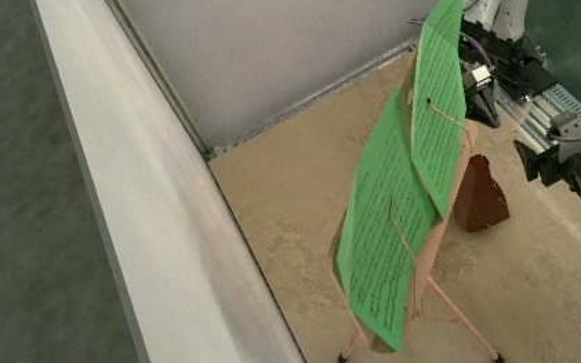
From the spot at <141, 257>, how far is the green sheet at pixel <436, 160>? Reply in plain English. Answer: The distance is about 21.0 inches.
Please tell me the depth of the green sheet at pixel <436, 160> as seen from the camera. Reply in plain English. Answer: Roughly 32.9 inches from the viewpoint.
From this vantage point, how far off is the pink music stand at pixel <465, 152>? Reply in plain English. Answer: About 36.1 inches from the camera.
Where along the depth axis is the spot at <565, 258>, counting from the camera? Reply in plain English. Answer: I'd estimate 48.2 inches.
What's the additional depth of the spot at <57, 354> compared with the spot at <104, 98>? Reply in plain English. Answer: About 67.6 inches.
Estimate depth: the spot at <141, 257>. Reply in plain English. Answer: Looks like 15.8 inches.
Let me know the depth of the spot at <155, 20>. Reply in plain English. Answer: It's 52.7 inches away.
